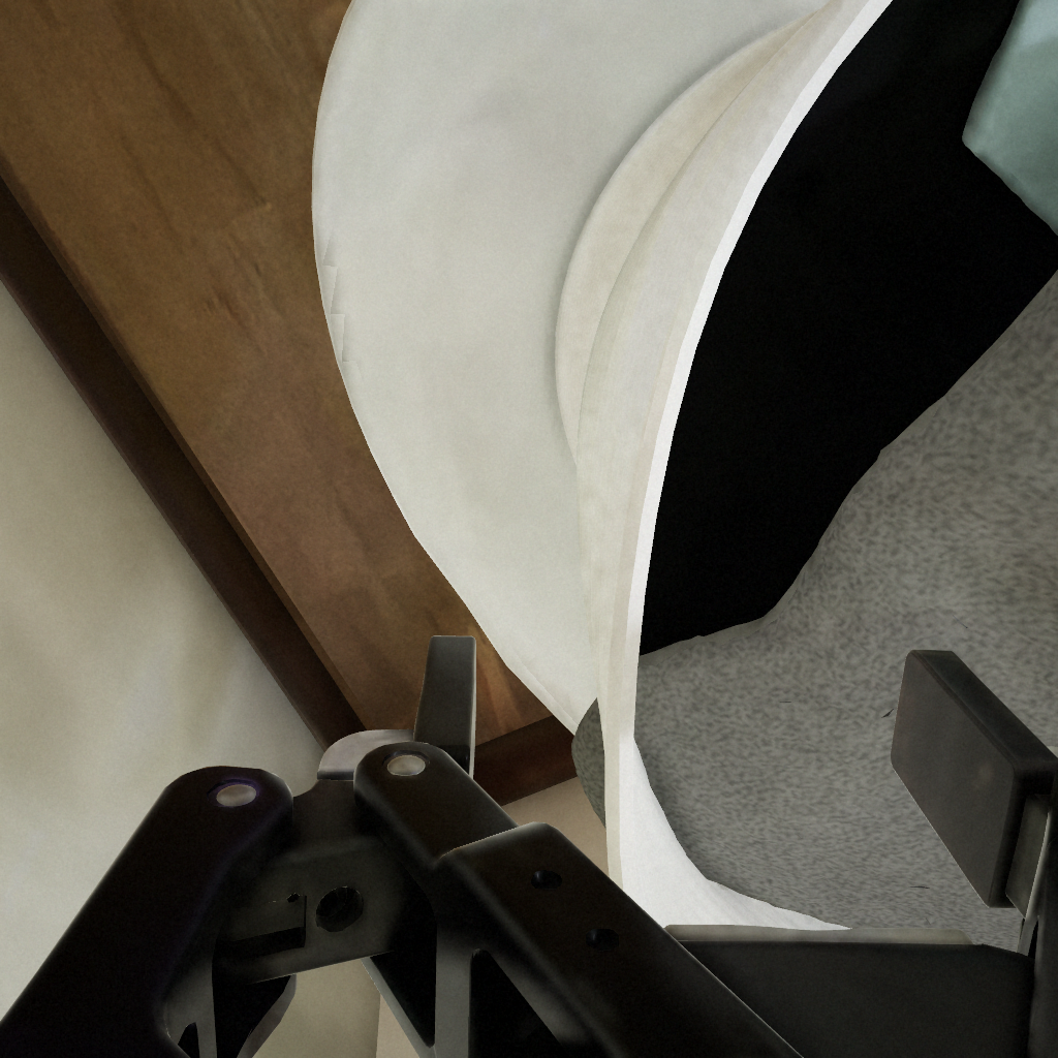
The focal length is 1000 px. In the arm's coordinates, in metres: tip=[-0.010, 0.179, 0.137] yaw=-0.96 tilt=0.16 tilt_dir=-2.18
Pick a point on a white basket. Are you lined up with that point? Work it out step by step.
White basket: pixel (692, 174)
Spot straight below the gripper: (629, 538)
Gap right in the picture ≈ 0.013 m
Gap up in the picture ≈ 0.071 m
Picture right, in the arm's axes = (cos(yaw), sin(yaw)) = (cos(-0.96), sin(-0.96)) = (0.574, -0.819)
Picture up, in the arm's axes = (-sin(yaw), cos(yaw)) = (0.819, 0.574)
Move = gap right * picture right + gap up * picture up = 0.013 * (0.574, -0.819) + 0.071 * (0.819, 0.574) = (0.066, 0.030) m
Goal = tip + move = (-0.010, 0.179) + (0.066, 0.030) = (0.056, 0.209) m
Length of the move = sqrt(0.066^2 + 0.030^2) = 0.072 m
Lined up (within 0.02 m)? 0.072 >= 0.02, so no
